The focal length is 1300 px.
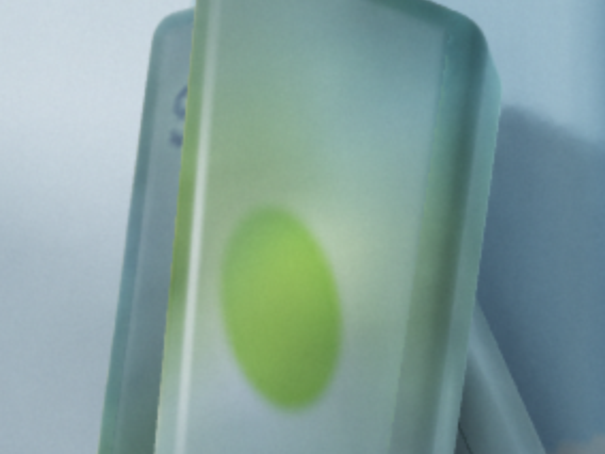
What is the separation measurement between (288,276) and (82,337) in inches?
7.79

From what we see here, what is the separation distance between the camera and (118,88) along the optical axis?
0.401 metres

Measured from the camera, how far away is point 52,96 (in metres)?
0.407

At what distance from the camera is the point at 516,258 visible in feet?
0.787

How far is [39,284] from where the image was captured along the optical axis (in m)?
0.389

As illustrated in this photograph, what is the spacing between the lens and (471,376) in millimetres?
210

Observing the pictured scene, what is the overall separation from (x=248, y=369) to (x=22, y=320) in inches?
8.26

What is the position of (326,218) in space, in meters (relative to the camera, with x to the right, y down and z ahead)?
(0.004, -0.001, 0.194)

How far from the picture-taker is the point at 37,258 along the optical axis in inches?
15.43

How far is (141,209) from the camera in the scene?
0.236 metres

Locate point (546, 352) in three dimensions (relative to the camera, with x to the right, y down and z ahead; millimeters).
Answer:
(44, 23, 233)

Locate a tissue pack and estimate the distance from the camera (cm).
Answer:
[405, 90], 19.7 cm

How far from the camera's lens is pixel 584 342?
0.232 metres

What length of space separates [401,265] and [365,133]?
2.2cm
